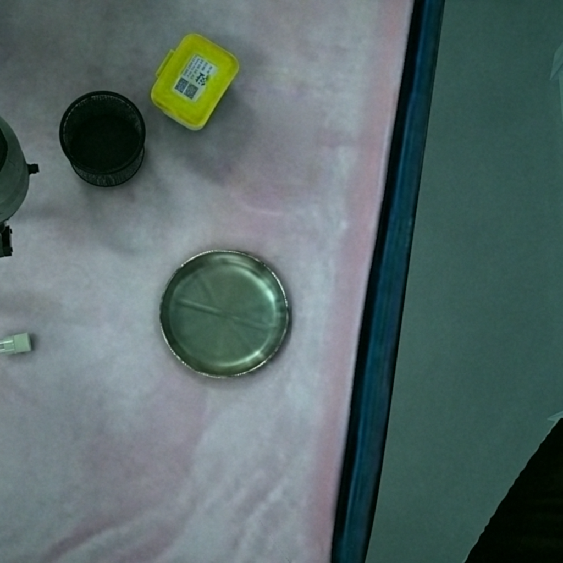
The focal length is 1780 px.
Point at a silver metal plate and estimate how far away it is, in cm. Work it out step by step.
Position in the image: (236, 290)
Opposite edges: (178, 267), (269, 359)
Size in the image = √((269 − 178)² + (359 − 267)²) = 129 px
True size ≈ 13.9 cm
Distance from the camera = focal length × true size ÷ size in the image = 1780 × 13.9 ÷ 129 = 191.8 cm
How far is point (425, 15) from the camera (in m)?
1.982
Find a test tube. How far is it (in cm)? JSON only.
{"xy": [23, 341], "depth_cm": 189.6}
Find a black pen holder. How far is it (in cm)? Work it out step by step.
Position in the image: (114, 139)
Opposite edges: (59, 139), (145, 139)
Size in the image = 145 − 59 = 86 px
True size ≈ 8.9 cm
Distance from the camera = focal length × true size ÷ size in the image = 1780 × 8.9 ÷ 86 = 184.2 cm
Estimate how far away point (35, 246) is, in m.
1.931
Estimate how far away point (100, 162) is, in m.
1.941
